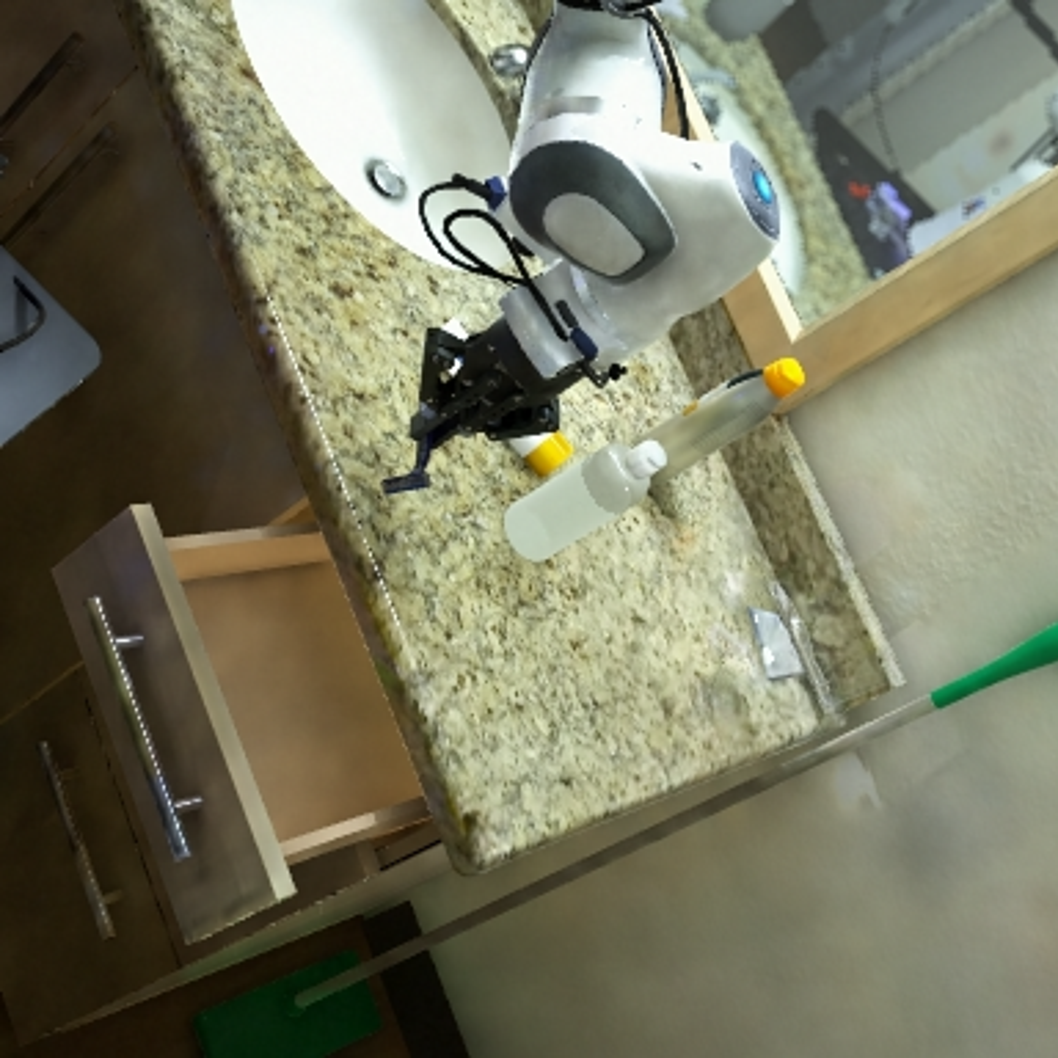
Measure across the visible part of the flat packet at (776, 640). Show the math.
Actual span ≈ 7.2 cm
Edges: (768, 611), (787, 677)
Span in pixels = √((787 - 768)² + (677 - 611)²) = 69 px
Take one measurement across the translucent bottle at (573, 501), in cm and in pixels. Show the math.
Actual span ≈ 5.6 cm
Edges: (556, 474), (592, 531)
Span in pixels = √((592 - 556)² + (531 - 474)²) = 67 px
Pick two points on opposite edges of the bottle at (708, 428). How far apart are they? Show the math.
Actual span ≈ 5.3 cm
Edges: (692, 402), (721, 448)
Span in pixels = √((721 - 692)² + (448 - 402)²) = 54 px
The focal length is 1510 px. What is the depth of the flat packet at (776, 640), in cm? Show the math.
Distance = focal length · actual span / span in pixels = 1510 · 7.2 / 69 = 157.6 cm
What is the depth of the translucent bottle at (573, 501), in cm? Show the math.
Distance = focal length · actual span / span in pixels = 1510 · 5.6 / 67 = 126.2 cm
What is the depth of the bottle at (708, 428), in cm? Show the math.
Distance = focal length · actual span / span in pixels = 1510 · 5.3 / 54 = 148.2 cm
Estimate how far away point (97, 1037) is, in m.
1.712
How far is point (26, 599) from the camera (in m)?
1.482
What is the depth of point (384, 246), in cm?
135.8
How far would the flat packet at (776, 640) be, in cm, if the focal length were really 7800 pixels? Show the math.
Distance = focal length · actual span / span in pixels = 7800 · 7.2 / 69 = 813.9 cm
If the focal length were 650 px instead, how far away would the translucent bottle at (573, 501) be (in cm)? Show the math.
Distance = focal length · actual span / span in pixels = 650 · 5.6 / 67 = 54.3 cm
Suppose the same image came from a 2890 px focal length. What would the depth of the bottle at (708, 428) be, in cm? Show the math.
Distance = focal length · actual span / span in pixels = 2890 · 5.3 / 54 = 283.6 cm
